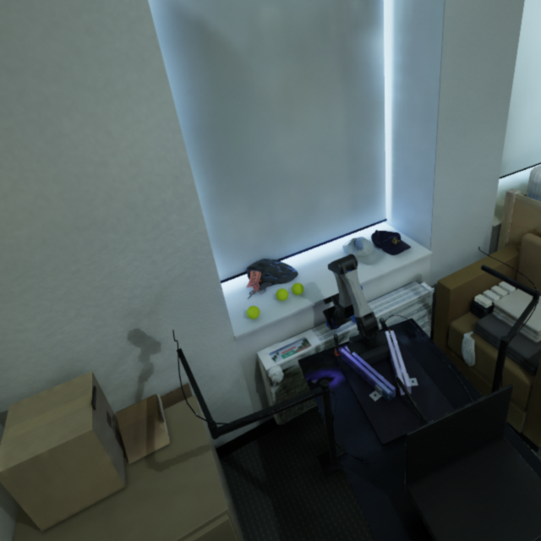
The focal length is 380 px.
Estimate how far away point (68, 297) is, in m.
1.373
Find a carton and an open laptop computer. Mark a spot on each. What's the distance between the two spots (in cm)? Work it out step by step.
Carton: at (72, 448), depth ≈ 120.4 cm
Open laptop computer: at (464, 455), depth ≈ 116.1 cm
Difference in the image plane ≈ 122.9 cm
Depth difference = 120.4 - 116.1 = 4.3 cm
Total distance = sqrt(difference in the image plane^2 + depth difference^2) = sqrt(122.9^2 + 4.3^2) = 123.0 cm
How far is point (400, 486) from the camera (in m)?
1.202
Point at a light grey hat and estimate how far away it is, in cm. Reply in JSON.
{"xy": [370, 257], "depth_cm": 225.2}
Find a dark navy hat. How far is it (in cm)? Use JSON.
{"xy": [390, 241], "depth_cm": 233.8}
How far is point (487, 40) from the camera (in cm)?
189.3
